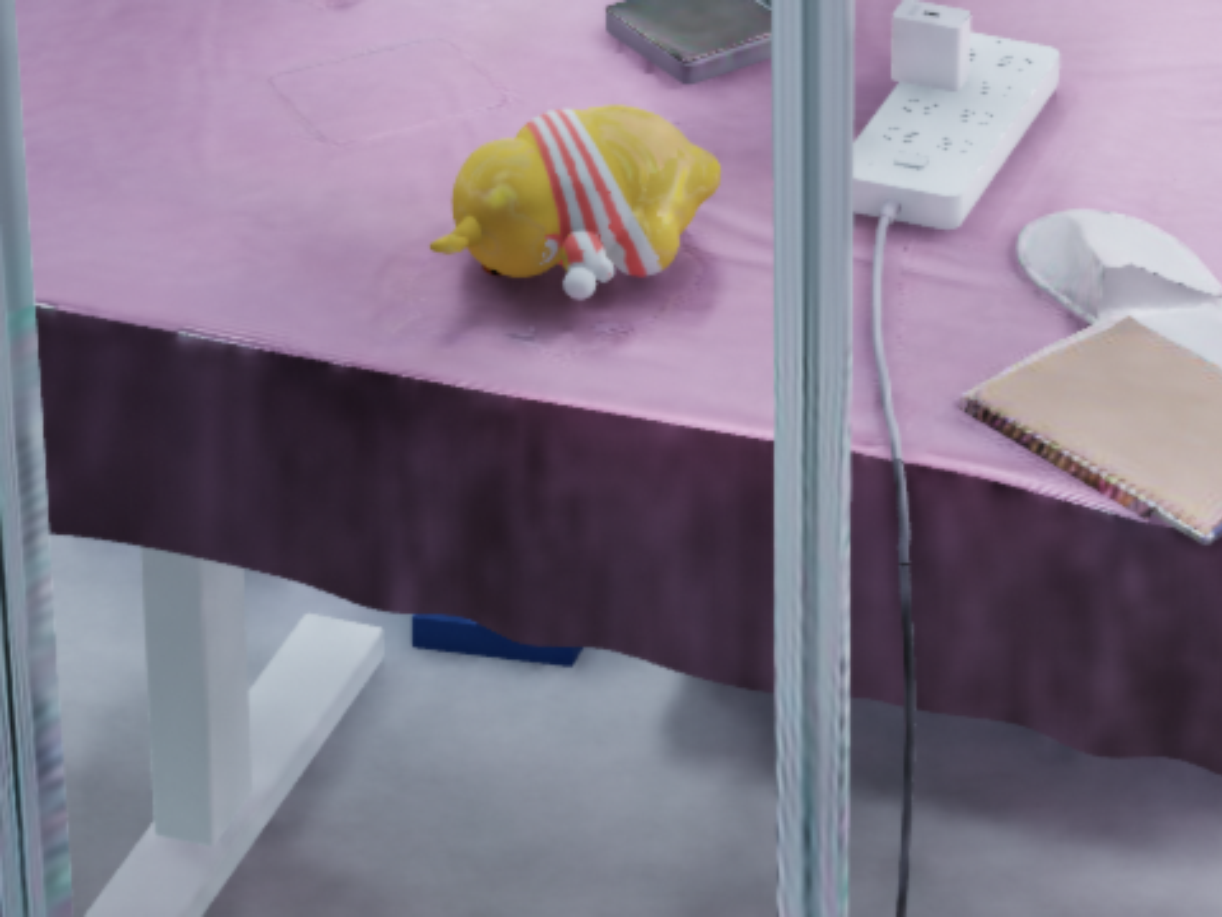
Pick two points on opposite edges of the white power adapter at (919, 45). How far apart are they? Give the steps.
Physical span: about 5.5 cm
Edges: (891, 45), (969, 45)
Span in the image = 969 - 891 = 78 px
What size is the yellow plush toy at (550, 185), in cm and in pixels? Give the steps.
Physical span: about 14.6 cm
Edges: (471, 155), (679, 235)
Span in the image = sqrt((679 - 471)^2 + (235 - 155)^2) = 223 px
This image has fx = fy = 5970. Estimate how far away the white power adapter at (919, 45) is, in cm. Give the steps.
Distance from the camera = focal length * physical span / span in the image = 5970 * 5.5 / 78 = 421.0 cm
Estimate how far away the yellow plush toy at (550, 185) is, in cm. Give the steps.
Distance from the camera = focal length * physical span / span in the image = 5970 * 14.6 / 223 = 390.9 cm
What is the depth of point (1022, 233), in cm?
399.6
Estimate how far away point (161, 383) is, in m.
3.900
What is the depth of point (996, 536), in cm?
374.7
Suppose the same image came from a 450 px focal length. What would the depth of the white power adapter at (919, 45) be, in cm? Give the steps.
Distance from the camera = focal length * physical span / span in the image = 450 * 5.5 / 78 = 31.7 cm
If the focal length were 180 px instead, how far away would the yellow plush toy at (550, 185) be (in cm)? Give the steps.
Distance from the camera = focal length * physical span / span in the image = 180 * 14.6 / 223 = 11.8 cm
